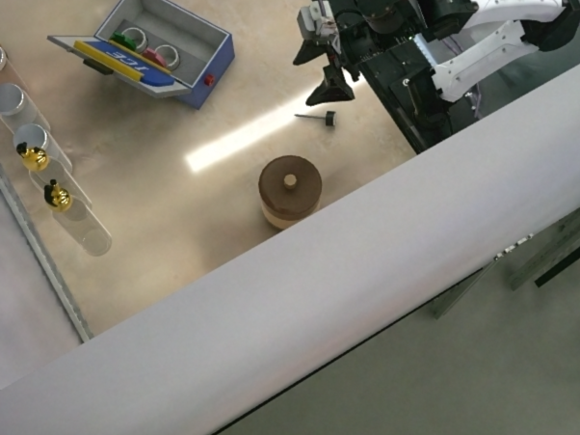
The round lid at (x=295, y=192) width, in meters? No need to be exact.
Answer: Around 0.1 m
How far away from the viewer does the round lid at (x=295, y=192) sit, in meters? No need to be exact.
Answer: Around 1.4 m
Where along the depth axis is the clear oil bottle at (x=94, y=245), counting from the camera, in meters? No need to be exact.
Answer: Around 1.4 m
